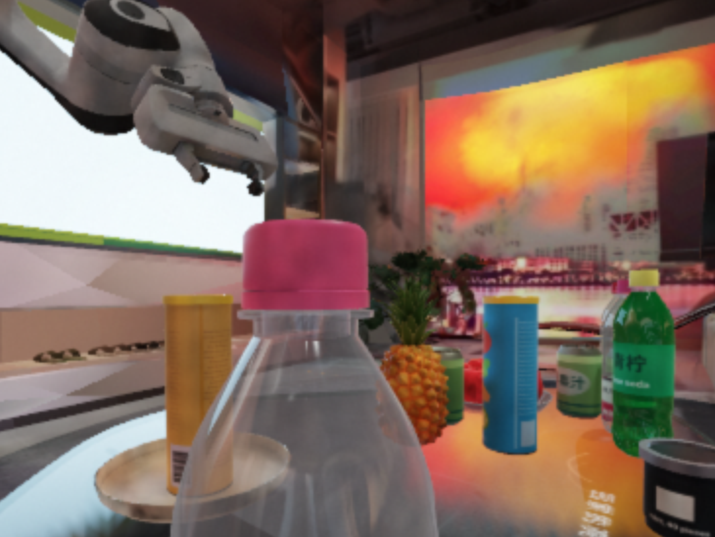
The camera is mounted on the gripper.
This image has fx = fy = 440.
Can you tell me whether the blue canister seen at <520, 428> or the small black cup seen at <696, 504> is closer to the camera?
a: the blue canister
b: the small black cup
b

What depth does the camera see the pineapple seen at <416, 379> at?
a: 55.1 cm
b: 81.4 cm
a

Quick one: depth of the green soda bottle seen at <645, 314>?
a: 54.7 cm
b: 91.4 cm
a

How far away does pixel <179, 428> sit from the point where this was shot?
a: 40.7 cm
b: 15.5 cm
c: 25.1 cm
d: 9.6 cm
a

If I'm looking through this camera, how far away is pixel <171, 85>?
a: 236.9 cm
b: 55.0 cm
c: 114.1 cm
b

